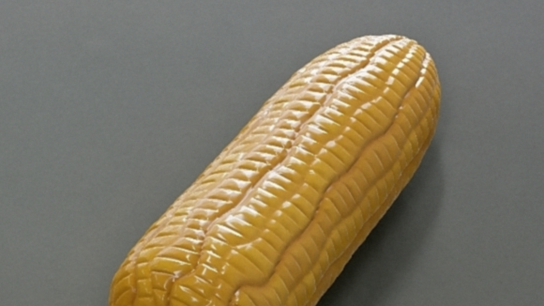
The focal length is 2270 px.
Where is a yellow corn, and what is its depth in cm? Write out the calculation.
Location: (341, 160)
Edge pixels: (217, 156), (347, 261)
Apparent size = sqrt((347 - 217)^2 + (261 - 156)^2) = 167 px
Physical size ≈ 4.3 cm
Depth = focal length * physical size / apparent size = 2270 * 4.3 / 167 = 58.4 cm
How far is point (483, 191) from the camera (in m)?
0.637
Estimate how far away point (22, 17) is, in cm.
66.0
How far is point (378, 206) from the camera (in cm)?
59.1
